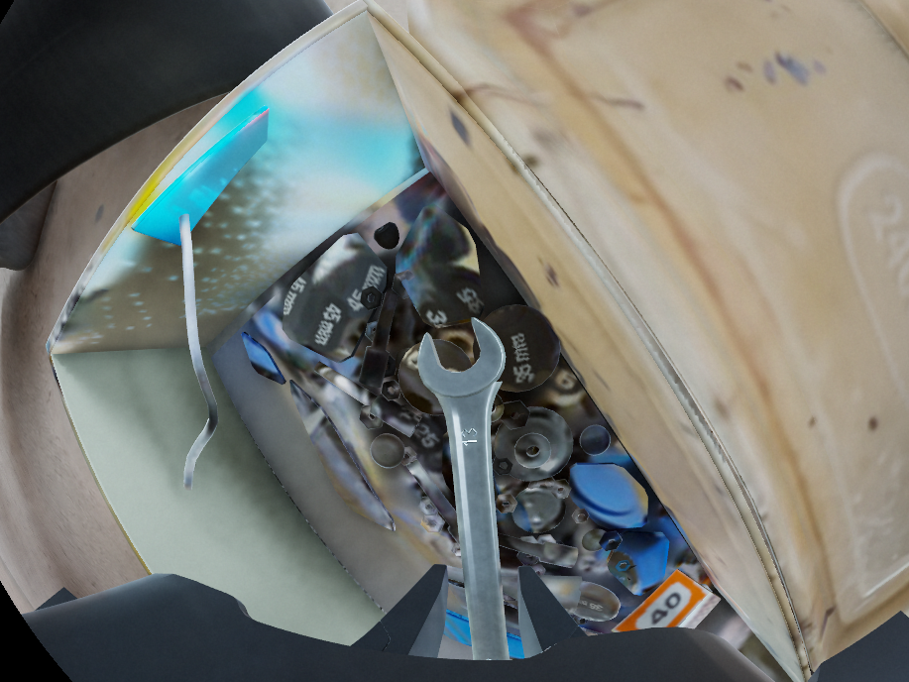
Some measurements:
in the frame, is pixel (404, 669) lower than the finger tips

Yes.

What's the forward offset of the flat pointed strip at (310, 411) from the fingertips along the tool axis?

Around 6.6 cm to go.

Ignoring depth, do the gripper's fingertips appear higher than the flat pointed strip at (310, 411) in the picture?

No.

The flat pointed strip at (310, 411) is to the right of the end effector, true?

No.

